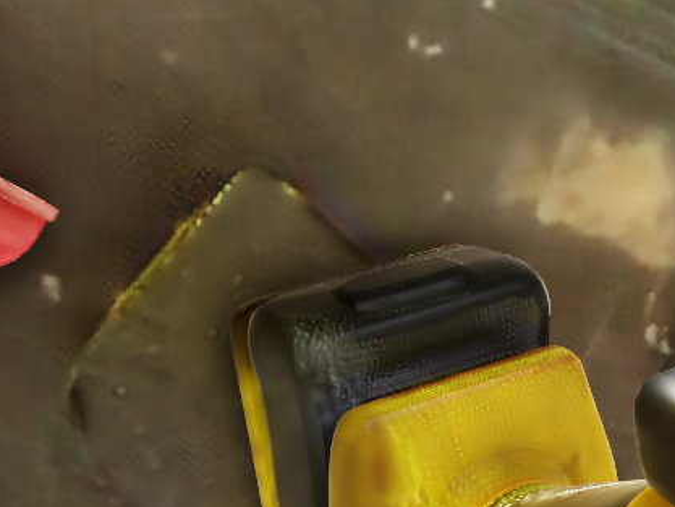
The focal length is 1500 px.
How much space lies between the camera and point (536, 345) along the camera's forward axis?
32.5 cm

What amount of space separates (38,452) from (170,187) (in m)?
0.06

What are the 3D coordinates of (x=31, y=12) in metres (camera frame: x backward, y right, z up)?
(-0.312, -0.063, 0.050)

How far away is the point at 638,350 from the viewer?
0.39 m

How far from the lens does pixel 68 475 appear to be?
1.085ft

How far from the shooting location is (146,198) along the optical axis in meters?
0.33

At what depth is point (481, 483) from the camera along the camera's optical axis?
29.7cm

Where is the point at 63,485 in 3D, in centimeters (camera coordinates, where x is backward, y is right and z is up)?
(-33.1, -5.9, -5.0)

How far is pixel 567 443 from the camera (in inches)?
12.17

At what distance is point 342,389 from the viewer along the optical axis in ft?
1.01

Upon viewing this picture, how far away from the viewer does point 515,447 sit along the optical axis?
0.30 metres

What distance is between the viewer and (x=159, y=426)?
33.7cm

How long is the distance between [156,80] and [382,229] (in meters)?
0.07

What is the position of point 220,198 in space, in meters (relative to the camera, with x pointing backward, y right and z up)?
(-0.335, -0.026, 0.012)
